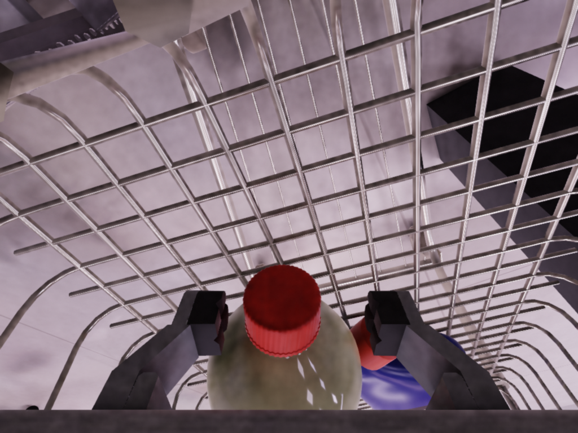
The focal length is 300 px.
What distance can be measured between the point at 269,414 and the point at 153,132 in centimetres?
9.5

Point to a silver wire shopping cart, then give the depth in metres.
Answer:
(46, 67), 0.035 metres

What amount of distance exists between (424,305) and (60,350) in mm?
1309

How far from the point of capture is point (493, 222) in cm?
80.2

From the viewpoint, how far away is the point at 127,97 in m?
0.095

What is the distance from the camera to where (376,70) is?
0.517 metres

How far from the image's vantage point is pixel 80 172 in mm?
600

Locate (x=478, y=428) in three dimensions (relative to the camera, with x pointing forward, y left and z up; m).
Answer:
(0.065, -0.042, -0.046)

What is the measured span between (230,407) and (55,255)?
2.757ft

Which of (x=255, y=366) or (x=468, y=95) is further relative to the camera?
(x=468, y=95)

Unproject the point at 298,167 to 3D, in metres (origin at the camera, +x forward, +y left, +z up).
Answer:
(0.119, -0.004, 0.020)

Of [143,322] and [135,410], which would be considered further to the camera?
[143,322]

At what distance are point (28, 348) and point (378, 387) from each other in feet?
4.338

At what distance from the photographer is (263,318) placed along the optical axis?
0.336 feet

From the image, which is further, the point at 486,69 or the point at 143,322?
the point at 143,322

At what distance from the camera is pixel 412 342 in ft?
0.322

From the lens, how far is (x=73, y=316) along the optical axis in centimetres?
92.8

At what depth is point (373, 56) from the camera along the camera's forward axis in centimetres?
50.1
